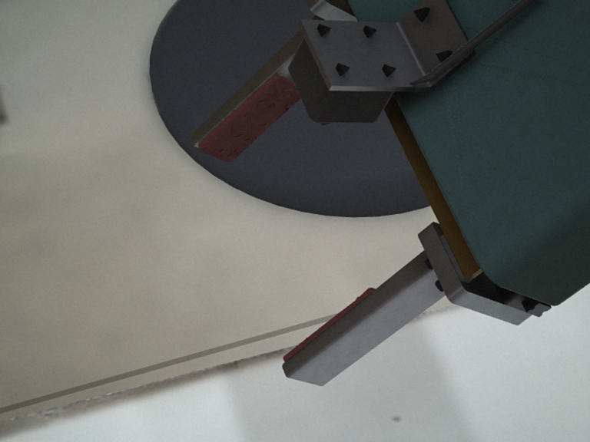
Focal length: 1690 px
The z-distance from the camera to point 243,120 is 57.9 cm.
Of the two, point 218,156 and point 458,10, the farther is point 218,156.
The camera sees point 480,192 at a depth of 48.4 cm.
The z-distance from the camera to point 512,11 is 48.3 cm.
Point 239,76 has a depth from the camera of 169.6 cm.
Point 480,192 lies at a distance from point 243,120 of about 12.1 cm.
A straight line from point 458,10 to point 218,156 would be 12.2 cm long.
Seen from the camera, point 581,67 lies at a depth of 47.0 cm.
